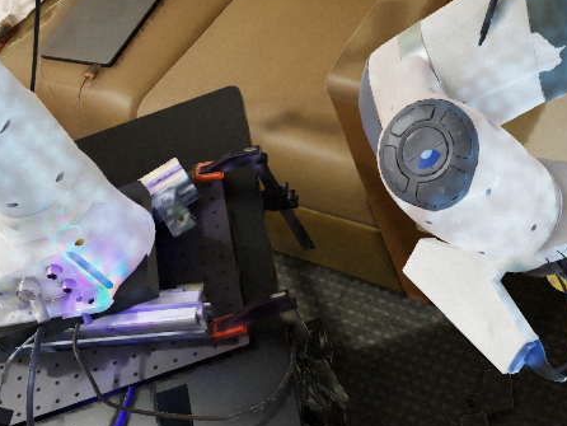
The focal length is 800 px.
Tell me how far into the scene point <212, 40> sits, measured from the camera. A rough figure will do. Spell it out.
one hundred eighty centimetres
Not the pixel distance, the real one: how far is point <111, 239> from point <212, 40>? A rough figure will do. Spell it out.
ninety-seven centimetres
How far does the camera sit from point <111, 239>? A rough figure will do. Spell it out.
ninety-two centimetres
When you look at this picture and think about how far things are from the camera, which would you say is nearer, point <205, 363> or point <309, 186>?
point <205, 363>
